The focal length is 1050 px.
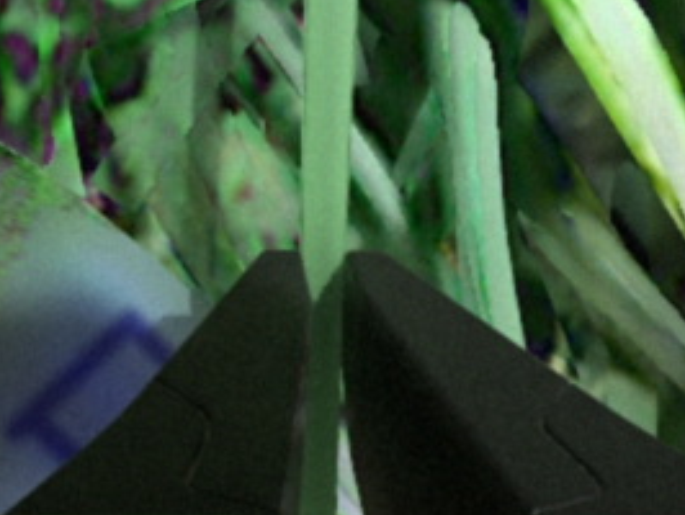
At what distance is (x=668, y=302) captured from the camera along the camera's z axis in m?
0.16

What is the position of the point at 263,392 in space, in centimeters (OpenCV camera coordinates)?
(-0.6, 0.9, 7.5)

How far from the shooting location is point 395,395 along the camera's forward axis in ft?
0.29

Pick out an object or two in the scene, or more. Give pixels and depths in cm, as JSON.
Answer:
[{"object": "green leaf", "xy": [336, 21], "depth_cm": 10.6}]

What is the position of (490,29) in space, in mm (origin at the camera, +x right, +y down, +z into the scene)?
(21, -32, 150)

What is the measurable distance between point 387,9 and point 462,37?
0.01m

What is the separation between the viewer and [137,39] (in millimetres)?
142

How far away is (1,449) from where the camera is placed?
0.13 m

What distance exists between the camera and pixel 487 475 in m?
0.07

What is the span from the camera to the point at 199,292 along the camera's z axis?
195 millimetres

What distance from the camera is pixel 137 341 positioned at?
0.463 feet

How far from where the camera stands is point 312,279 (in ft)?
0.36
